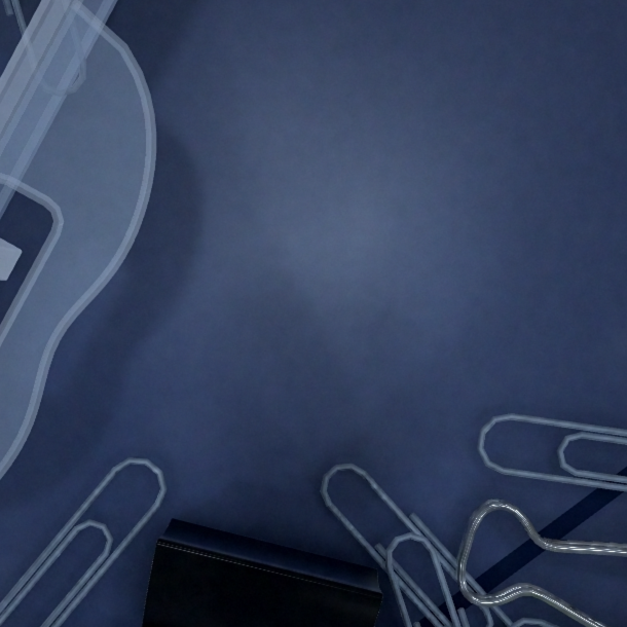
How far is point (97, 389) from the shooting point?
13.7 centimetres

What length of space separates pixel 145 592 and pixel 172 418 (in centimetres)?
2.7

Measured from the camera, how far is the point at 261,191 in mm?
137

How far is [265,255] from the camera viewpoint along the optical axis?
137 mm

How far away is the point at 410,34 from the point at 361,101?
0.012 meters

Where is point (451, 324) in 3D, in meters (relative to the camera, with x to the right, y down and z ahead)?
(0.021, 0.002, 0.137)

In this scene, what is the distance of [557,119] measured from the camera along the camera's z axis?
0.136 m

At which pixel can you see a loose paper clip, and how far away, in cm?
[90, 522], 13.6 cm

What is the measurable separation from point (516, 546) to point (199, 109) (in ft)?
0.267

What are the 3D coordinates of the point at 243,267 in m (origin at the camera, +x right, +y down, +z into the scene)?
(-0.011, -0.007, 0.137)

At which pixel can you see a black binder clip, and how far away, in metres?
[289,603], 0.125 metres

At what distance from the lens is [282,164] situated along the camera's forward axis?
137 mm

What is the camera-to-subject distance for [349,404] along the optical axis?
5.40 inches

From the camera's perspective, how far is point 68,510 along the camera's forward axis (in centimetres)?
13.8

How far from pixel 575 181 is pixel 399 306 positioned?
32 mm

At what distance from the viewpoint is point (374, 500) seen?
0.451 ft
